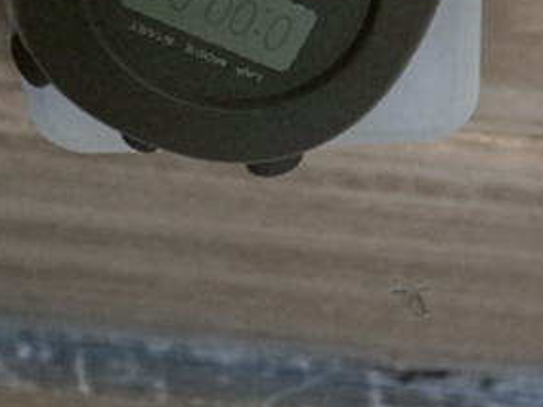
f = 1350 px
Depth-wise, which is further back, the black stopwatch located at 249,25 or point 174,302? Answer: point 174,302
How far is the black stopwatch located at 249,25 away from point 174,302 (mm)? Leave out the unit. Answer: 110
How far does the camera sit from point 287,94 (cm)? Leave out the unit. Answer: 20.2
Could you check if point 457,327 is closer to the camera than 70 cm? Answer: yep
